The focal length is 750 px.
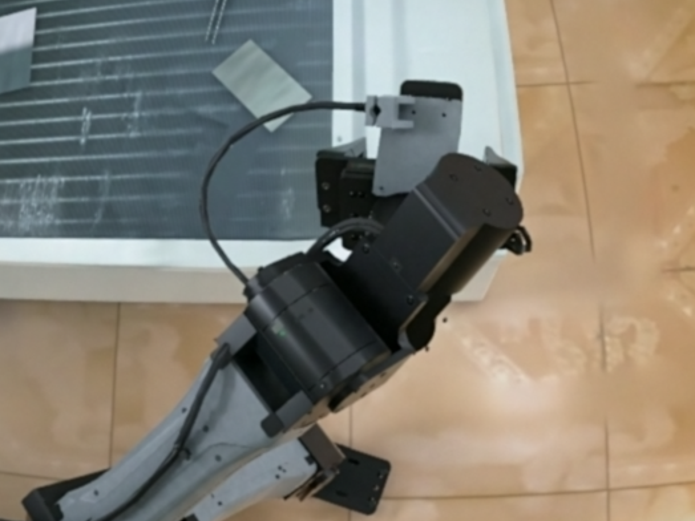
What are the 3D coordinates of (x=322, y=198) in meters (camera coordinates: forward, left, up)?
(0.557, 0.019, 0.046)

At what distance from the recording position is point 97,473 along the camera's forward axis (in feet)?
1.69

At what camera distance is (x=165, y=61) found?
0.71m

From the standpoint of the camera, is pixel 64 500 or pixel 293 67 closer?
pixel 64 500

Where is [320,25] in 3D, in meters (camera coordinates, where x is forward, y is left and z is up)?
(0.704, 0.022, 0.226)

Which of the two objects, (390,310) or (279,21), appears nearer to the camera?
(390,310)

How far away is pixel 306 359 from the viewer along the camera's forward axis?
386mm

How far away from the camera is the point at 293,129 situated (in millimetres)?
678

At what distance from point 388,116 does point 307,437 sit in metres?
0.39

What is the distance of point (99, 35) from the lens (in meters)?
0.73

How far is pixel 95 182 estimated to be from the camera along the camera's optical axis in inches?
27.09

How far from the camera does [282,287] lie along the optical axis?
397mm

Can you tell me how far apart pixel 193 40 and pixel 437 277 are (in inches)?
16.98

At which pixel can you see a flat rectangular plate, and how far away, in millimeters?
(16, 55), 739 millimeters

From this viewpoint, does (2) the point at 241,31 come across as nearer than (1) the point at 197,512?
No

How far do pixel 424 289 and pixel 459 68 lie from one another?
1.069ft

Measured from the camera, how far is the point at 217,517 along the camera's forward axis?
0.59 meters

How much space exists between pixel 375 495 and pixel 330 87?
1.526 ft
